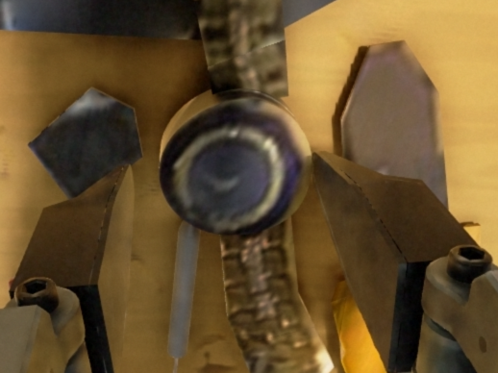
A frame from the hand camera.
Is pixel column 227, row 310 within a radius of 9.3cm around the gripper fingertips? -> Yep
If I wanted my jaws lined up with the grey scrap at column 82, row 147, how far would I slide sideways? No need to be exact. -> 3cm left
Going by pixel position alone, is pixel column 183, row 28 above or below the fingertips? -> Above
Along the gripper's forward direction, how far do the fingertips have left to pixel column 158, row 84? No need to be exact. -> 1cm
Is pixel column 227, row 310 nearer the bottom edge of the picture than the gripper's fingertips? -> Yep
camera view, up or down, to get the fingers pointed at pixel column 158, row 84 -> Up
